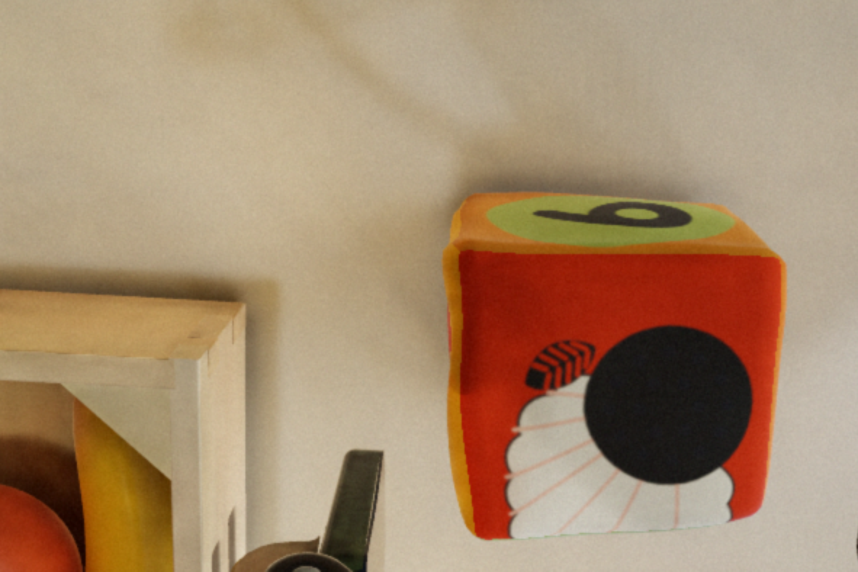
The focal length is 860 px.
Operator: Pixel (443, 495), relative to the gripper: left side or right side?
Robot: left
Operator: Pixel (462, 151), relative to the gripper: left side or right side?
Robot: left
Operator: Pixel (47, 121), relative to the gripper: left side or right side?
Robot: left
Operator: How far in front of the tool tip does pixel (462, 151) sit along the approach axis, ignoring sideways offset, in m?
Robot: 0.120 m
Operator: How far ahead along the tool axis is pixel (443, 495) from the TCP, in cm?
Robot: 12.3 cm
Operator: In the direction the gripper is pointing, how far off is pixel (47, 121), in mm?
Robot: 120 mm
